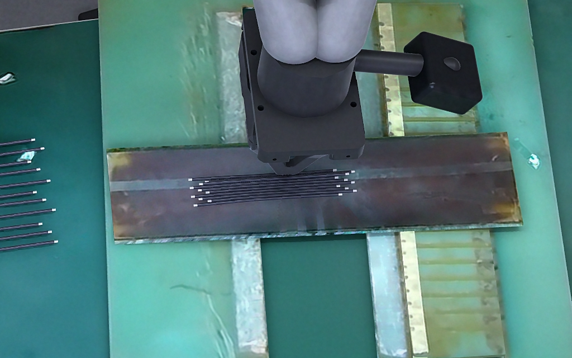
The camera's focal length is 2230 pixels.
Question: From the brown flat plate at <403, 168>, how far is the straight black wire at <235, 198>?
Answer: 0.11 metres

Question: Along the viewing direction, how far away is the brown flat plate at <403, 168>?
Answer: 1.46 metres

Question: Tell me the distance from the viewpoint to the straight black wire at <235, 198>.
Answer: 1.44 metres

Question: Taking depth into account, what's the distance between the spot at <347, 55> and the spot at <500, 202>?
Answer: 0.20 metres

